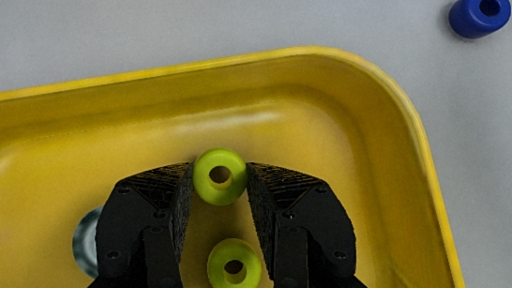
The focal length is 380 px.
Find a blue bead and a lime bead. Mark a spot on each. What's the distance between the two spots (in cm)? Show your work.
Blue bead: at (478, 14), depth ≈ 21.6 cm
Lime bead: at (228, 159), depth ≈ 18.2 cm
Gap across the image ≈ 16.5 cm
Depth gap = 21.6 - 18.2 = 3.4 cm
Total distance = sqrt(gap across the image^2 + depth gap^2) = sqrt(16.5^2 + 3.4^2) = 16.8 cm
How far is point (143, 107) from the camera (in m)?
0.22
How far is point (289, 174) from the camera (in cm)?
16.2
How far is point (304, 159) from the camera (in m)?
0.22
